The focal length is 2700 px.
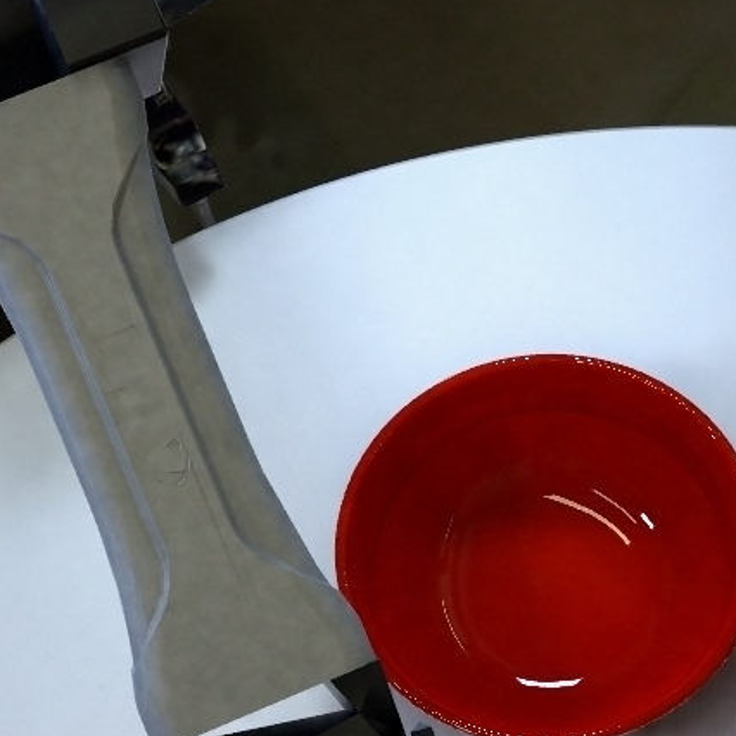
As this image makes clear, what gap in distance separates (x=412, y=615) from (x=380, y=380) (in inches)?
4.55

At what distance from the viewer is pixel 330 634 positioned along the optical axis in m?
0.730

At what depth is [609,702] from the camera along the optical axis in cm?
104.5

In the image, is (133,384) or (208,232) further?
(208,232)

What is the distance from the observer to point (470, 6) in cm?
211.2

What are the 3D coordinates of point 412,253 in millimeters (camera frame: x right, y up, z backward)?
(19, 49, -1161)

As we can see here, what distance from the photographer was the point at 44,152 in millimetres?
731

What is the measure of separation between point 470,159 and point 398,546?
0.198m

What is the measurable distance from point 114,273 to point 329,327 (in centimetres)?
42.0

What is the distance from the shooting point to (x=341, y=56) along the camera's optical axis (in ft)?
6.889

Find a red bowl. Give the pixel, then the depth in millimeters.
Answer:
(469, 524), 1091 millimeters

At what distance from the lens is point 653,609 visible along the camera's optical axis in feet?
3.509

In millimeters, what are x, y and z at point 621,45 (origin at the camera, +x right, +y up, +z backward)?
(195, 248, -2085)

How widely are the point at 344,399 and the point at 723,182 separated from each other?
19.1cm

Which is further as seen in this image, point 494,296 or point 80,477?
point 494,296

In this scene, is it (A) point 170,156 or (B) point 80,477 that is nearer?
(B) point 80,477

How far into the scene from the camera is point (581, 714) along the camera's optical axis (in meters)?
1.042

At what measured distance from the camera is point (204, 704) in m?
0.725
